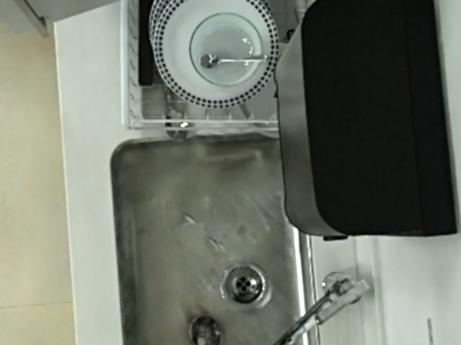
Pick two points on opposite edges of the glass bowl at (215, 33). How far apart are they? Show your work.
Actual size: about 15.2 cm
Edge pixels: (225, 11), (225, 86)
Size in pixels = 86 - 11 = 75 px
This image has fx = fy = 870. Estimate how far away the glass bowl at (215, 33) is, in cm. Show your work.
Distance = focal length * actual size / size in pixels = 870 * 15.2 / 75 = 176.3 cm
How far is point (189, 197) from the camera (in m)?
2.027
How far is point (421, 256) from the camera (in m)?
1.429
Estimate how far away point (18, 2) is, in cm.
117.1
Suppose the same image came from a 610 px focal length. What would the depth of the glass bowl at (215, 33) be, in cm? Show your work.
Distance = focal length * actual size / size in pixels = 610 * 15.2 / 75 = 123.6 cm
